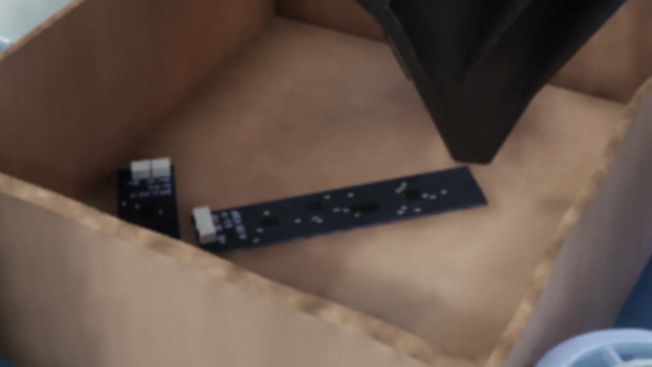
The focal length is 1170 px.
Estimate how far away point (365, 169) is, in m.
0.396
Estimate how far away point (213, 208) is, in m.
0.385
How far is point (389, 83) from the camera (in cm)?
43.3
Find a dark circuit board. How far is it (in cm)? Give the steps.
Position in the image: (347, 210)
Opposite edges: (194, 233), (479, 188)
Apparent span = √((479 − 194)² + (233 − 188)²) = 289 px
Actual span ≈ 9.4 cm
Distance = focal length × actual span ÷ apparent span = 1170 × 9.4 ÷ 289 = 38.1 cm
